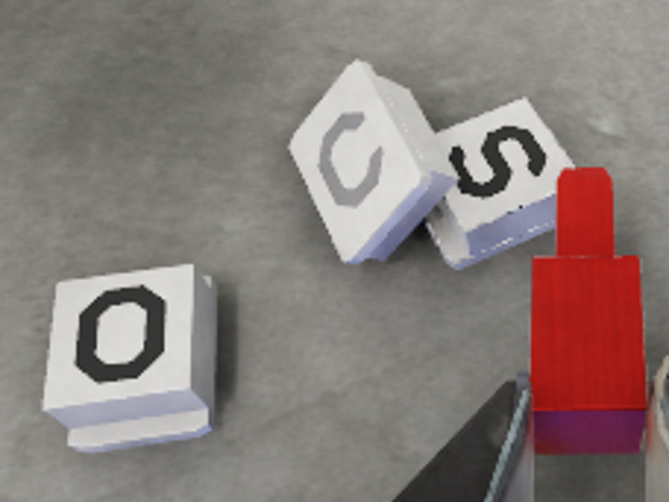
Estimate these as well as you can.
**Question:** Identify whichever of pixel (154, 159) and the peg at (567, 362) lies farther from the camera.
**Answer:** pixel (154, 159)

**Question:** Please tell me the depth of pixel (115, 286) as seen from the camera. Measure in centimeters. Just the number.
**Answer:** 15.7

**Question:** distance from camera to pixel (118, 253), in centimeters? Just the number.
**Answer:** 17.6

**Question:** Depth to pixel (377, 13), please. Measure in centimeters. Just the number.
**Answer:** 19.8

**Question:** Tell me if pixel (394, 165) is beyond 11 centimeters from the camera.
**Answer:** yes

